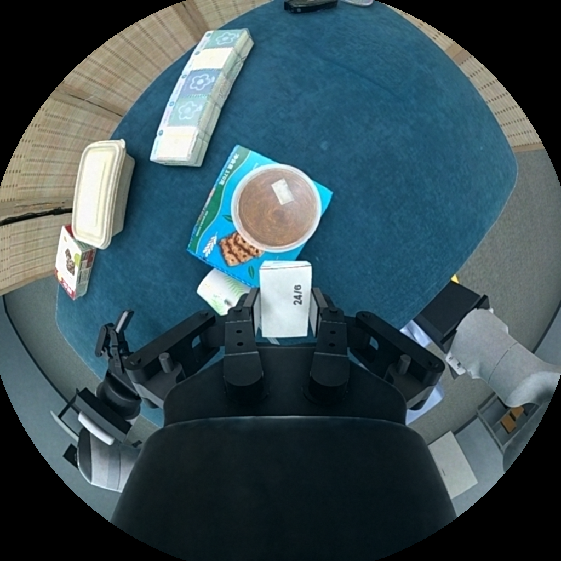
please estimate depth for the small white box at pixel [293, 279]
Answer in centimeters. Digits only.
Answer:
14.5
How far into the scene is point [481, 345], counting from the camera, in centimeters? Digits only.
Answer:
25.9
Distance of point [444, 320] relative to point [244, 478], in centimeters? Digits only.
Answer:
54.2
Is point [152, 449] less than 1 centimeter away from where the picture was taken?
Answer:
No.
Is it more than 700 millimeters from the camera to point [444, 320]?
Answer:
No.
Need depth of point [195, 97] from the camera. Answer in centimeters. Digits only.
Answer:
18.5
